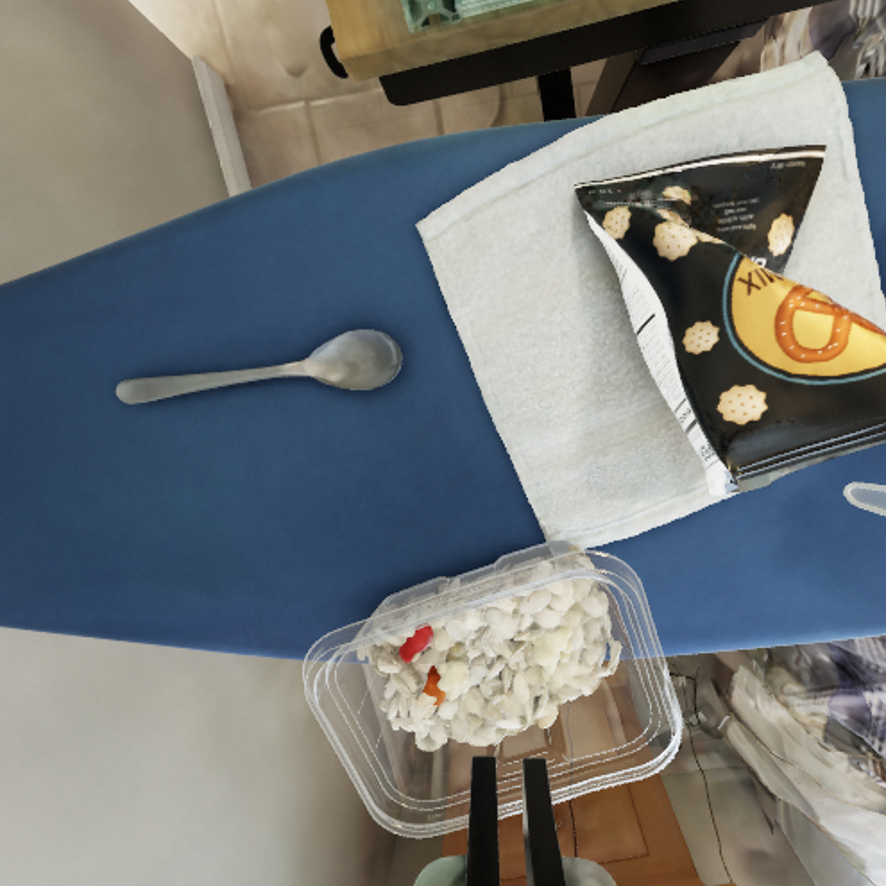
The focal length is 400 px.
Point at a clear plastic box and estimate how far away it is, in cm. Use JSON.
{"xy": [589, 752], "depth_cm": 23.0}
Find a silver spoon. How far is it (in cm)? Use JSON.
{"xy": [351, 367], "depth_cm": 23.8}
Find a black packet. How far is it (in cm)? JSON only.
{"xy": [765, 387], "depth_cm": 15.9}
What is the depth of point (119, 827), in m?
0.505
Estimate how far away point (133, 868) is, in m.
0.515
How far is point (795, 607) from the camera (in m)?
0.278
